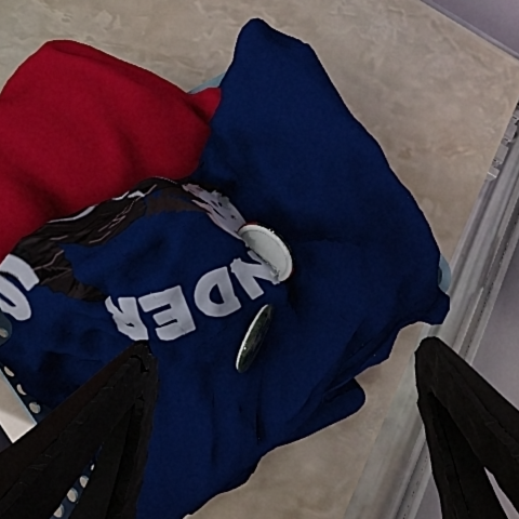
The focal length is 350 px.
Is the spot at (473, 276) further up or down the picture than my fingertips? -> Up
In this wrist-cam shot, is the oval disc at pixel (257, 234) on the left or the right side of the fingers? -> Left
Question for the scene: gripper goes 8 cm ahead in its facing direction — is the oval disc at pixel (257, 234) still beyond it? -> Yes
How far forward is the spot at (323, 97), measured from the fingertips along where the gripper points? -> 18.1 cm
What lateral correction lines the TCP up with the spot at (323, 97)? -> Right: 2.1 cm
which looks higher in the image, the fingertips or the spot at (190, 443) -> The fingertips
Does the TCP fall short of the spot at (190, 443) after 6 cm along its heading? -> No
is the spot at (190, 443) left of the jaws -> Yes
